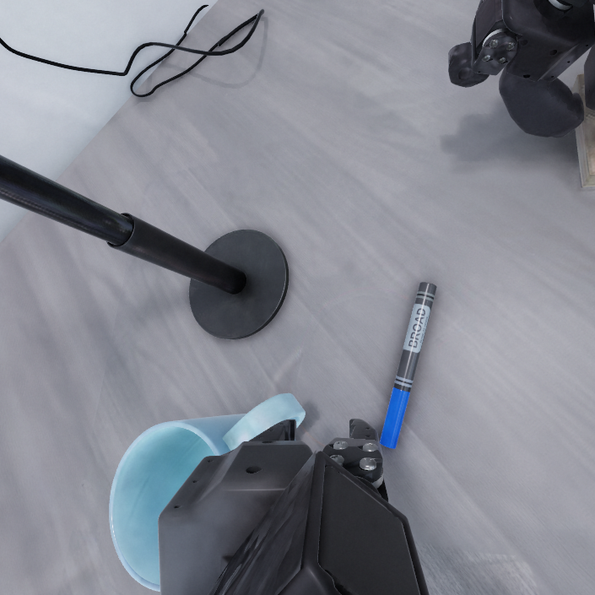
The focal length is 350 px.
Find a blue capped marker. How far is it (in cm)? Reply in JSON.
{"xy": [423, 311], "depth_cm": 29.4}
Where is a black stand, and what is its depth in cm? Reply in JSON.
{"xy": [220, 285], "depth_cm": 34.1}
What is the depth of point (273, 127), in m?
0.419
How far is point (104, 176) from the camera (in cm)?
50.2
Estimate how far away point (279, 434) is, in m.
0.166
